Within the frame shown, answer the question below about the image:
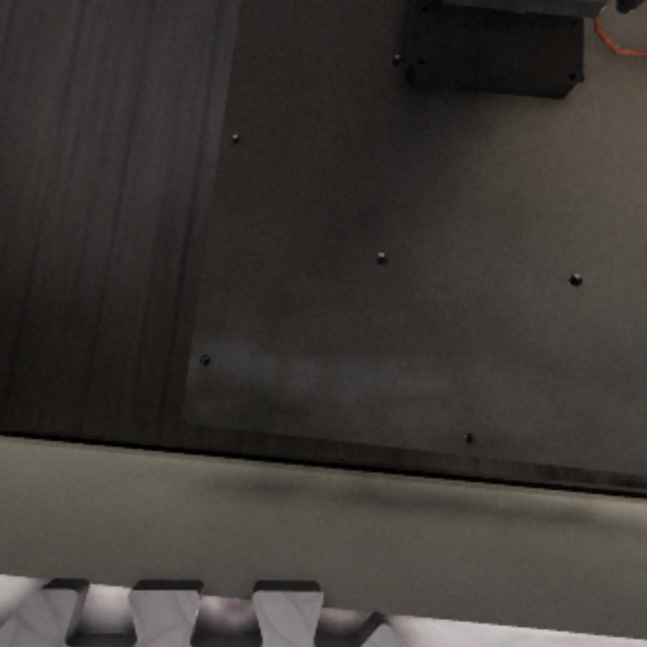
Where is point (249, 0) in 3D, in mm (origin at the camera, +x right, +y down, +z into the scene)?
(-93, -325, 422)

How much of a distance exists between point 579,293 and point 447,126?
21.0 cm

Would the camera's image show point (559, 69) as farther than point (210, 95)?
No

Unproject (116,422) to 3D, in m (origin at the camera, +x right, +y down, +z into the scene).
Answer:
(-0.429, 0.211, 0.575)

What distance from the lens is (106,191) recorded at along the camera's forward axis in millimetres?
726

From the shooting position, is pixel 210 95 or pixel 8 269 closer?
pixel 8 269

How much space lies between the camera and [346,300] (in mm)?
334

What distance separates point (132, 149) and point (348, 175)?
2.112 feet

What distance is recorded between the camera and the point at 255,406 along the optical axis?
28.7 centimetres

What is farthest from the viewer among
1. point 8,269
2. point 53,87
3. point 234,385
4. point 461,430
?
point 53,87

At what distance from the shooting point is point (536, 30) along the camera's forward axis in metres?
0.44

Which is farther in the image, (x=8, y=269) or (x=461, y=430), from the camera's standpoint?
(x=8, y=269)

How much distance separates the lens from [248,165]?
1.187 feet

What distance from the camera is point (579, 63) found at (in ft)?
1.43

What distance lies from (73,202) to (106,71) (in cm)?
32.6

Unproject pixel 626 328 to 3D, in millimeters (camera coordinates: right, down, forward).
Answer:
(273, 20, 371)

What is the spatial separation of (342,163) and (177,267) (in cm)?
46.6

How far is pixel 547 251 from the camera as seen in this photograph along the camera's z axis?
38.4 cm

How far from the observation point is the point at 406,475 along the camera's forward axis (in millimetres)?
570

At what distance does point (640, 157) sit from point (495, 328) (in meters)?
0.24

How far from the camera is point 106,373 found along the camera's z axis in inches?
23.73

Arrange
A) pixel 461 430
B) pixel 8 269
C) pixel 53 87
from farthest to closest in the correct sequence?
pixel 53 87 > pixel 8 269 > pixel 461 430

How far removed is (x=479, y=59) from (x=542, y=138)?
0.326 feet
